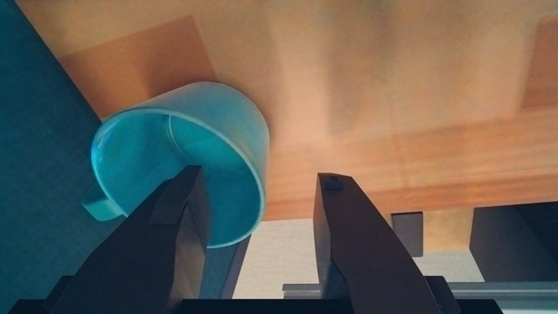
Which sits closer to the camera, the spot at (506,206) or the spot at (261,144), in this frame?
That's the spot at (261,144).

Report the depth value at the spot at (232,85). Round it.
Close to 4 inches.

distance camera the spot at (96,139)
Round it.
The spot at (96,139) sits about 3 inches away.

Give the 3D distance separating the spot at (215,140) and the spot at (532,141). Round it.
approx 5 inches

